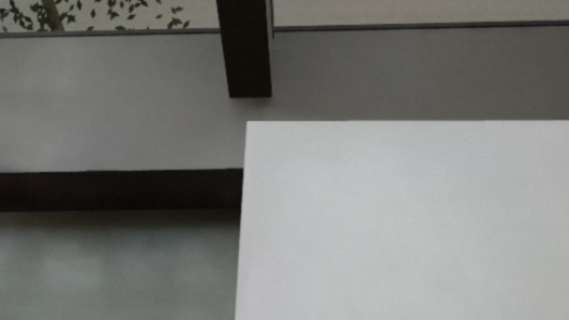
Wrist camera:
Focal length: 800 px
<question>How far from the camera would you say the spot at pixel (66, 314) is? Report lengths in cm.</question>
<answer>119.5 centimeters</answer>
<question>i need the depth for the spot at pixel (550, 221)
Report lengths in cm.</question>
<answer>38.9 centimeters</answer>
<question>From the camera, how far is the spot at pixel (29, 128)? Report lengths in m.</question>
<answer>1.258 meters</answer>
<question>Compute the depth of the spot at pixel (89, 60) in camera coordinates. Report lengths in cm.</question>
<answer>133.7 centimeters</answer>
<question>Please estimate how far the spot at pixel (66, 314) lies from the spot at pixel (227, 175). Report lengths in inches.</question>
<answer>12.5 inches</answer>
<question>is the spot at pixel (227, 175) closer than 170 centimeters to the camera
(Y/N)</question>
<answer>Y</answer>
